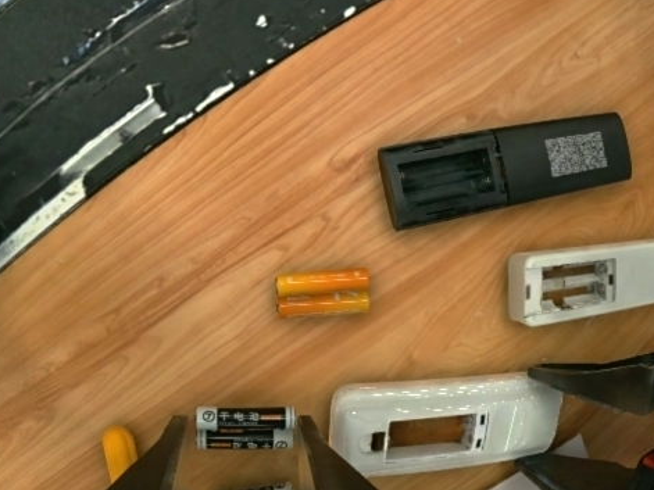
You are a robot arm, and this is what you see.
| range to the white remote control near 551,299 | 23.6 cm. |
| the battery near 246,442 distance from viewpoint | 19.0 cm. |
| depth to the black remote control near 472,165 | 23.2 cm. |
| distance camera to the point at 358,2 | 21.9 cm. |
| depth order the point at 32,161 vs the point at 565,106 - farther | The point at 565,106. |
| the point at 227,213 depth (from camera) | 21.9 cm. |
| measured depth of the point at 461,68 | 23.1 cm. |
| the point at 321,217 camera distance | 22.6 cm. |
